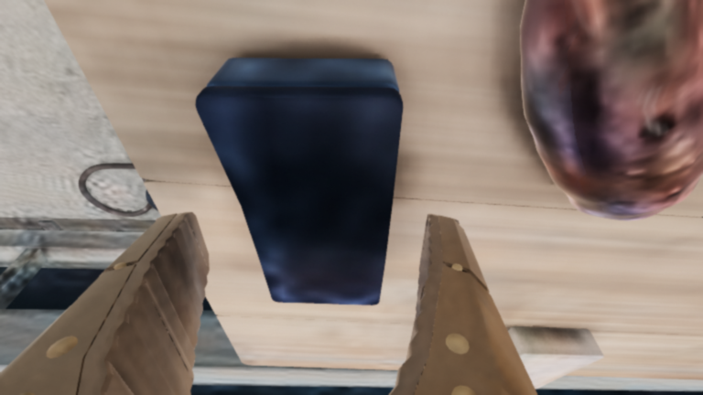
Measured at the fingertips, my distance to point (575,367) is 12 inches.
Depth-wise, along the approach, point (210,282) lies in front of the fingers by 2 inches.
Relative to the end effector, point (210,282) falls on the left.
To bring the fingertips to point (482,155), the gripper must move 3 inches to the right, 1 inch up and 1 inch forward.
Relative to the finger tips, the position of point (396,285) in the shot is lower.
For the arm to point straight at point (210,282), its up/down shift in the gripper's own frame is 3 inches down.
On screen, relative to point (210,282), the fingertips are higher.
